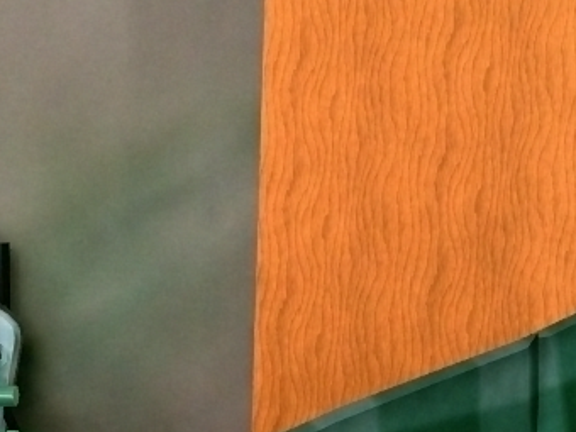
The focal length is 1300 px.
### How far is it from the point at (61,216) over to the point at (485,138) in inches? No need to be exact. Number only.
11

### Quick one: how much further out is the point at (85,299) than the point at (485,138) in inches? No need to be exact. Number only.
4

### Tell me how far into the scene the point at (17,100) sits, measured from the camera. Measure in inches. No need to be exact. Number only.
32

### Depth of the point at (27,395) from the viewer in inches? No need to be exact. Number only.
32

